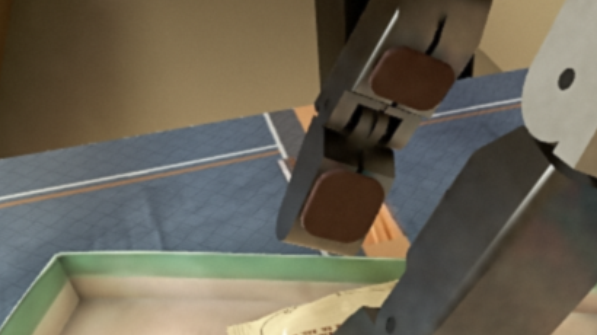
**Tell me: the surface at (439, 76) or the surface at (577, 283), which is nearer the camera?**
The surface at (577, 283)

**What's the camera depth reading for the surface at (102, 310)?**
Around 0.34 meters

**The surface at (439, 315) — depth?**
Around 0.16 meters

**In this picture, how far from the camera is the surface at (326, 233)?**
Around 0.27 meters

**Please tell me the depth of the surface at (171, 112) as seen from the camera.**
Around 1.93 meters

**How far away does the surface at (546, 281) sit from the point where this was shot?**
Around 0.15 meters

